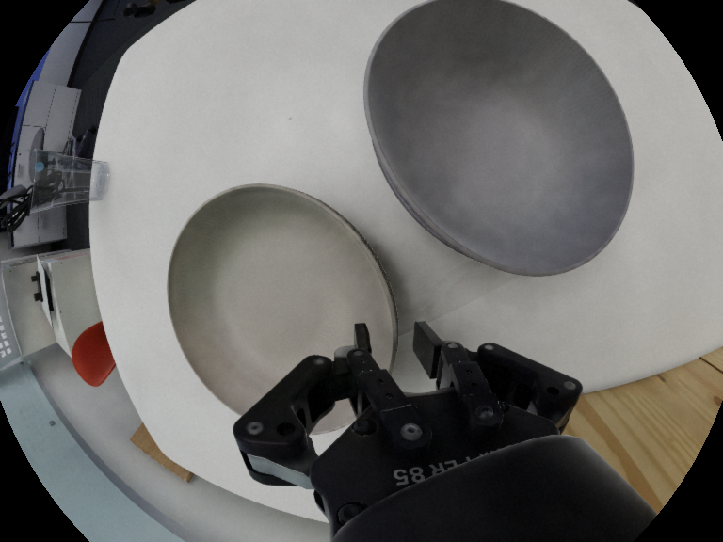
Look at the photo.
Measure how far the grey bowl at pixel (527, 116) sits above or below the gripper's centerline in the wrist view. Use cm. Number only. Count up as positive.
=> 16.4
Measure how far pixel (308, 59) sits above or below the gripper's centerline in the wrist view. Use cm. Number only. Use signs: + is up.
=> 23.9
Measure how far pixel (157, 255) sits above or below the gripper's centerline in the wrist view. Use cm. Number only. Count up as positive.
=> 4.3
